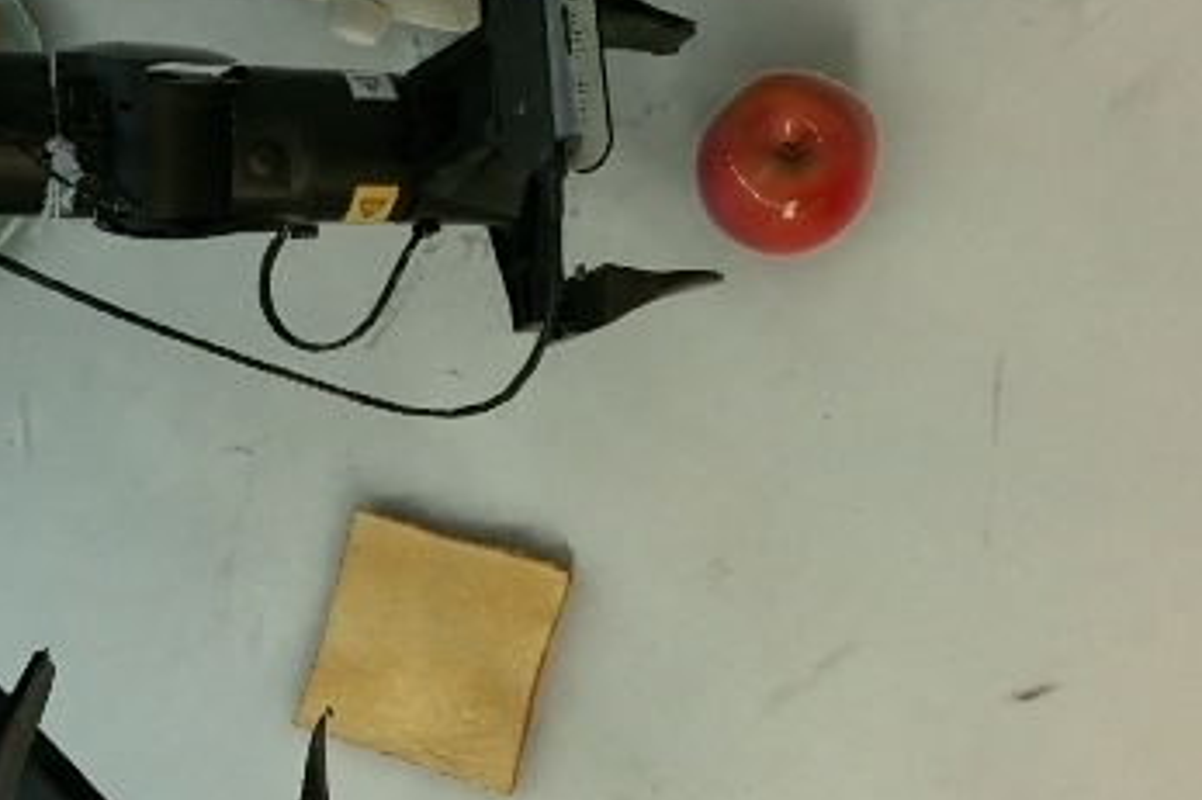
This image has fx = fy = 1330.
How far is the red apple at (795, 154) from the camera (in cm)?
54.8
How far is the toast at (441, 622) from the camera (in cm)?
65.6
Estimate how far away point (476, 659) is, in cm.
64.7
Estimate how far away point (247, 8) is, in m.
0.69
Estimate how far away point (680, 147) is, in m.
0.65
